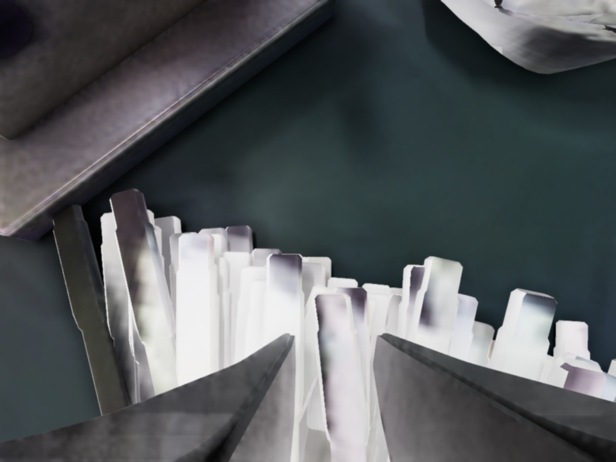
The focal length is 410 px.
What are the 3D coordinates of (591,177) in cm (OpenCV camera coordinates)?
(11.3, -2.1, 16.3)

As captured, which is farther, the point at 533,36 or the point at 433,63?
the point at 433,63

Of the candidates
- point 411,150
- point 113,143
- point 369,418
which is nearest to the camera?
point 369,418

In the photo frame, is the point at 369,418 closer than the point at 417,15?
Yes

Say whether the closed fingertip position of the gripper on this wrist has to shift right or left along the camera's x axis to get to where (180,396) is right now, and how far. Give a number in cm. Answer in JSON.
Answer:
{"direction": "left", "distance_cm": 1.9}

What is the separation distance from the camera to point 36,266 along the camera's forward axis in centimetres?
15.4

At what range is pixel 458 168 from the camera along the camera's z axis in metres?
0.163

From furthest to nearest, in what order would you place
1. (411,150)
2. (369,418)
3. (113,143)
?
(411,150) → (113,143) → (369,418)

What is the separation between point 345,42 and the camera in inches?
6.75

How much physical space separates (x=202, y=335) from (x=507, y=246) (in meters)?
0.118

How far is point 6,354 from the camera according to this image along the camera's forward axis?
149 millimetres

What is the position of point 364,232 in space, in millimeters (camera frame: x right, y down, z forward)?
(22, 1, 158)

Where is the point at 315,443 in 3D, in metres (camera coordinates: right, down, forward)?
(0.002, 0.062, 0.118)

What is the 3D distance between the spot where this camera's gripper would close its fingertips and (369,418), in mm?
27

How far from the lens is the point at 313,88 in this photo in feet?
0.550

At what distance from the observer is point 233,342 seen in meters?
0.128

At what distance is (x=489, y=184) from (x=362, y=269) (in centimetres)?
6.1

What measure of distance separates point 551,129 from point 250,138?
123 millimetres

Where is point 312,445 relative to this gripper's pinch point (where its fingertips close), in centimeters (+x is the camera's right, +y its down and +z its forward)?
(-0.5, 3.4, 2.1)

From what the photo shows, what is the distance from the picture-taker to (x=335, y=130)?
165 mm

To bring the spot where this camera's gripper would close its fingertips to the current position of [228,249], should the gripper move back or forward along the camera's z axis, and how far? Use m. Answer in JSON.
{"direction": "forward", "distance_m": 0.052}

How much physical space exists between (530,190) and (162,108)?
144mm

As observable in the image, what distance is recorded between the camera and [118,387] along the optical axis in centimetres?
13.6

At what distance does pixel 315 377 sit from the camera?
0.113m

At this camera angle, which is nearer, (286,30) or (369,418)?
(369,418)

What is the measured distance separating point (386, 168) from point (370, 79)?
3.9 cm

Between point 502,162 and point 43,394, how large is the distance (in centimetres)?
19.4
